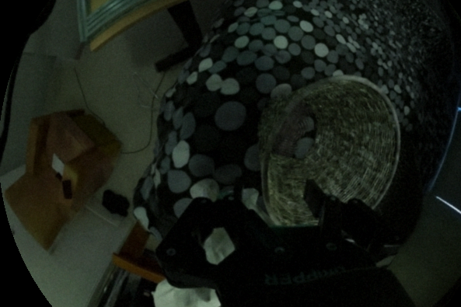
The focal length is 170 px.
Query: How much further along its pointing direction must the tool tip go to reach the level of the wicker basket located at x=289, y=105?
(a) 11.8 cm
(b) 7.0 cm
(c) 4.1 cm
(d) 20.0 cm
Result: (c)
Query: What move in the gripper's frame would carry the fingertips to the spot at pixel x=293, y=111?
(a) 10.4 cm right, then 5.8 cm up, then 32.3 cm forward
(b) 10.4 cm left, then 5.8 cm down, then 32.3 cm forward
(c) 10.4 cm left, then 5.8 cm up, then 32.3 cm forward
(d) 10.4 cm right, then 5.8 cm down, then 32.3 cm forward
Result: (a)
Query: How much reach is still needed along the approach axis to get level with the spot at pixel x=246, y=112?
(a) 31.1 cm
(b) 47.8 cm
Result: (a)
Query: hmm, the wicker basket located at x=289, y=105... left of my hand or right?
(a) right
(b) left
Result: (a)
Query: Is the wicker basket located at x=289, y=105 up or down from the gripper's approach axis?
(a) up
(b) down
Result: (a)
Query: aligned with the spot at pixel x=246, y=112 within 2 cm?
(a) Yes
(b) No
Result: (b)
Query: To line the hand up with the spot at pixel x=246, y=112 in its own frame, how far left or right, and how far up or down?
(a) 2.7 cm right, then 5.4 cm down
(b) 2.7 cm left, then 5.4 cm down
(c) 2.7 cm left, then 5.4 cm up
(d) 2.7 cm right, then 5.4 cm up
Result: (c)
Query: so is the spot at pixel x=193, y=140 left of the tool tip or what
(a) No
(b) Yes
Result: (b)
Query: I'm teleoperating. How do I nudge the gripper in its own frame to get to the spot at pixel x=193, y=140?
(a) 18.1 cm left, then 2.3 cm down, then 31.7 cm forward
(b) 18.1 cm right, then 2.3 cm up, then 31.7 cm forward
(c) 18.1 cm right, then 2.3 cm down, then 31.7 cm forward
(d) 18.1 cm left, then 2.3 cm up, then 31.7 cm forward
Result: (a)
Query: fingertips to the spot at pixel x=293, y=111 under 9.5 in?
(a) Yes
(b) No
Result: (b)
